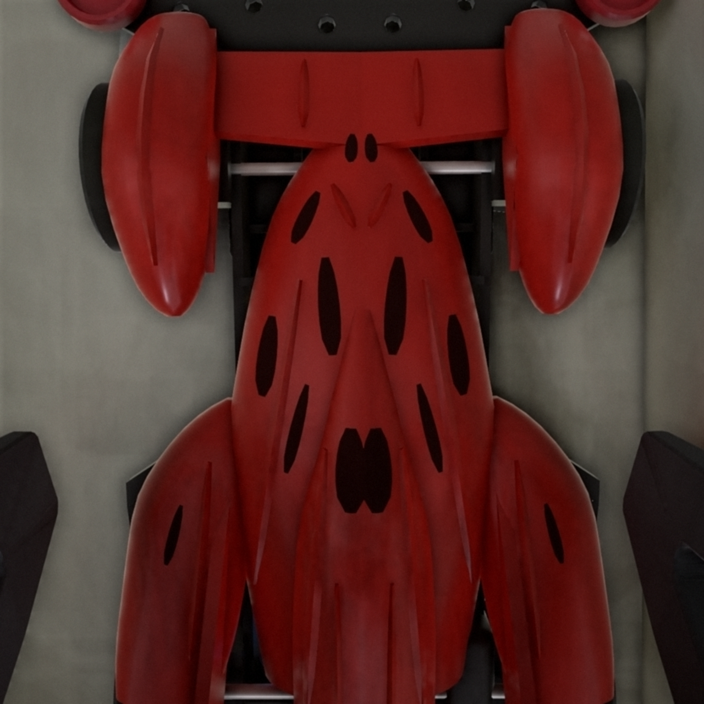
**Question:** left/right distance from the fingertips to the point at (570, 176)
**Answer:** Seen from the wrist camera, the point at (570, 176) is offset from the fingertips by 2.9 cm to the right.

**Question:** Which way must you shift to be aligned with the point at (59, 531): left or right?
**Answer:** To grasp the point at (59, 531), the jaws have to slide left.

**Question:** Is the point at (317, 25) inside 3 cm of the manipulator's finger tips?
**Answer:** No.

